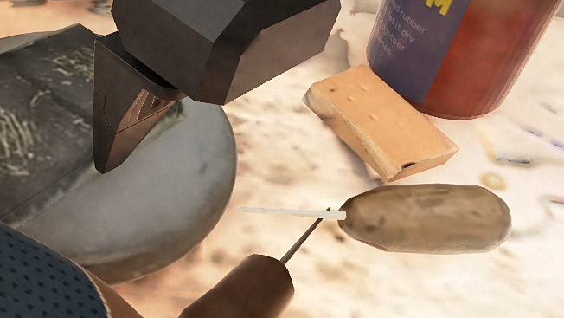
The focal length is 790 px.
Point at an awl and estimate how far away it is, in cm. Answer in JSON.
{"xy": [482, 219], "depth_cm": 29.8}
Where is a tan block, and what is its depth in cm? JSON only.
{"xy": [386, 133], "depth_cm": 34.0}
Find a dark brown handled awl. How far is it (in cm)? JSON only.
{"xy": [254, 314], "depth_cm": 24.9}
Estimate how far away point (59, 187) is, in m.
0.284
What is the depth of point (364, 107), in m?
0.352
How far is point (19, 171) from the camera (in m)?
0.282
